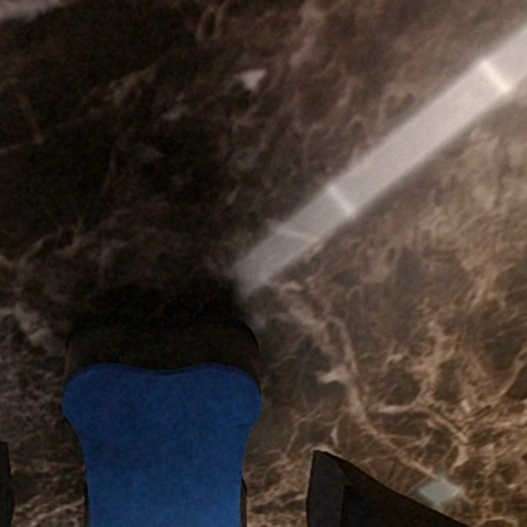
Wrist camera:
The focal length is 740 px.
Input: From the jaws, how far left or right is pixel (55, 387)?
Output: 24 millimeters to the left
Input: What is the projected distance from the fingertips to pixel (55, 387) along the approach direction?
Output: 10 millimeters
